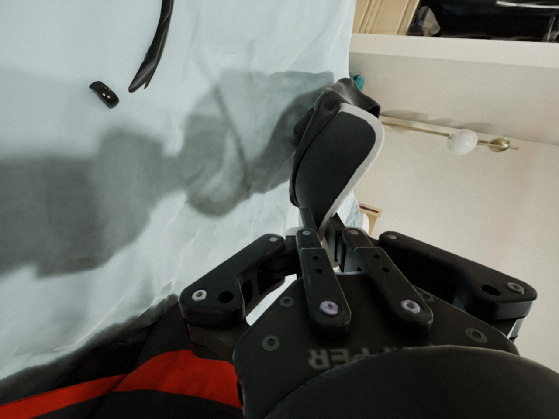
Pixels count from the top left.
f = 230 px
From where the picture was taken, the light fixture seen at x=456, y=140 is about 1473 mm away.
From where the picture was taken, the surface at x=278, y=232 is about 366 mm away.
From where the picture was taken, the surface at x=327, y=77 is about 311 mm away.
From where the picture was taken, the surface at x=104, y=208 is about 108 mm away.
